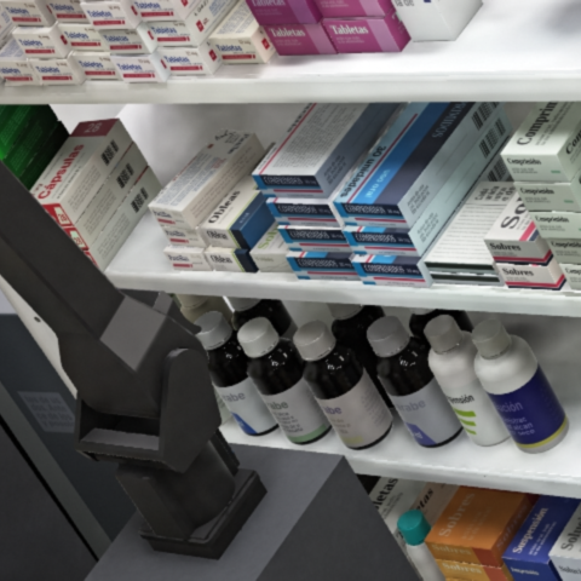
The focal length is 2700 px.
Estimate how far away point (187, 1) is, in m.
1.973
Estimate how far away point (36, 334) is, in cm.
241.2
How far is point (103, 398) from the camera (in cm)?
170.4
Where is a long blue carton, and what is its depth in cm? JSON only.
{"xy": [436, 147], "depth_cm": 205.4}
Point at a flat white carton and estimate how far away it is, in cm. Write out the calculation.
Position in the image: (189, 211)
Edge pixels: (163, 225), (251, 132)
Size in the image = sqrt((251 - 163)^2 + (225 - 132)^2) = 128 px
Real size: about 10.6 cm
Distance from the camera = focal length * real size / size in the image = 2700 * 10.6 / 128 = 223.6 cm
